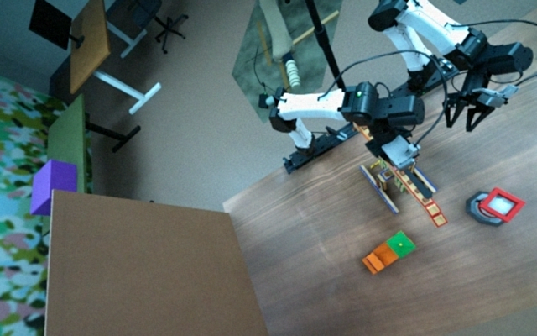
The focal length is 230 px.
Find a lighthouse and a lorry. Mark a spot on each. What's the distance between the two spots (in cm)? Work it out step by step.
Lighthouse: at (491, 202), depth ≈ 67.7 cm
Lorry: at (380, 254), depth ≈ 83.3 cm
Difference in the image plane ≈ 32.9 cm
Depth difference = 83.3 - 67.7 = 15.6 cm
Straight-line distance = √(difference in the image plane² + depth difference²) = √(32.9² + 15.6²) = 36.4 cm
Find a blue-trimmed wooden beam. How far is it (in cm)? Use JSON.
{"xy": [393, 207], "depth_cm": 85.2}
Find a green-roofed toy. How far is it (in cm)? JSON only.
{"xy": [403, 242], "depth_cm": 73.6}
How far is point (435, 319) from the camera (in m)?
0.745
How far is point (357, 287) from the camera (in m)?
0.867
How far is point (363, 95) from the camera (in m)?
0.502
